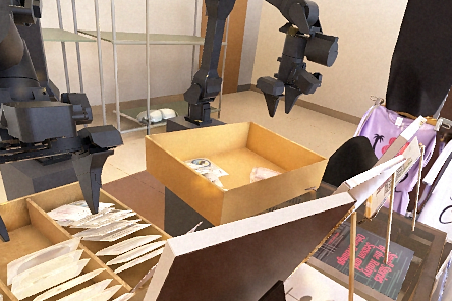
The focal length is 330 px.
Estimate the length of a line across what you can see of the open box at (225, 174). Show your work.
Physical span ≈ 36.1 cm
Opposite edges: (161, 183), (327, 161)
Span in pixels = sqrt((327 - 161)^2 + (183 - 161)^2) = 167 px
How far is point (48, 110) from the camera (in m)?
0.301
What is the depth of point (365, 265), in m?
0.541
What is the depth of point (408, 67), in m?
1.342
